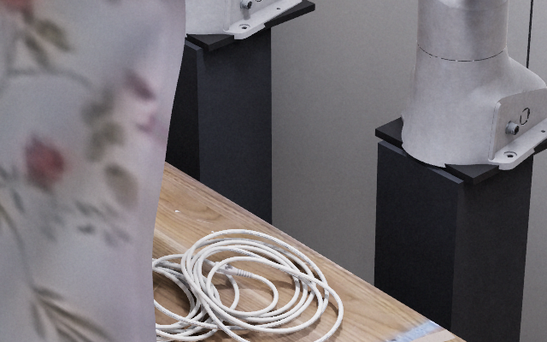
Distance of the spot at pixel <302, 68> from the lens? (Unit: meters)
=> 3.45 m
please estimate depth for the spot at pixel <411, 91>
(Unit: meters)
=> 2.32 m
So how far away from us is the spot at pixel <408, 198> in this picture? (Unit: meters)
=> 2.35 m
